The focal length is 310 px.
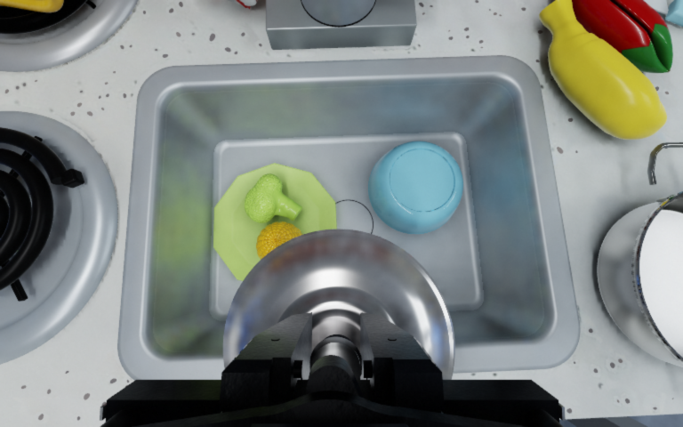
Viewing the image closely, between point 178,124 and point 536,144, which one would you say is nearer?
point 536,144

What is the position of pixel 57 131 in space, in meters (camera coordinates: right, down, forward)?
(-0.174, -0.050, 0.191)

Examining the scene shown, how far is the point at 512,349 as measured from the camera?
0.17 m

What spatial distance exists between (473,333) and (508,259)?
0.06 meters

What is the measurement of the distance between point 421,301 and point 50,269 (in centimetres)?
20.8

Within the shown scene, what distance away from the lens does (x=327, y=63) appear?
203 mm

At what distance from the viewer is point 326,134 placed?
26.3 centimetres

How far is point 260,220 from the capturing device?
235 mm

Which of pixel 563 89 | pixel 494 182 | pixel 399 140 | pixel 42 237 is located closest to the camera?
pixel 42 237

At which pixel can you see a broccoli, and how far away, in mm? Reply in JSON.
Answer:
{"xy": [260, 209], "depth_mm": 231}

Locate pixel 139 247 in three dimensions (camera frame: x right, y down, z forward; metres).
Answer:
(-0.118, 0.020, 0.182)

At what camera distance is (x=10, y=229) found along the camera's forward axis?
16.8 cm

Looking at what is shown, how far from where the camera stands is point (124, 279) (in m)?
0.18

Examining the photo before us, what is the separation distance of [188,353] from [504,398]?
166 mm

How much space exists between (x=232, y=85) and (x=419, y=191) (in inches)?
5.81

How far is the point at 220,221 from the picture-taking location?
250mm

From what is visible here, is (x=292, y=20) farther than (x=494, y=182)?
No

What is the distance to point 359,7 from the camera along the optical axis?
0.18m

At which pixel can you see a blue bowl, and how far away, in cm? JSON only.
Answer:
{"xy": [422, 187], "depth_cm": 23.3}
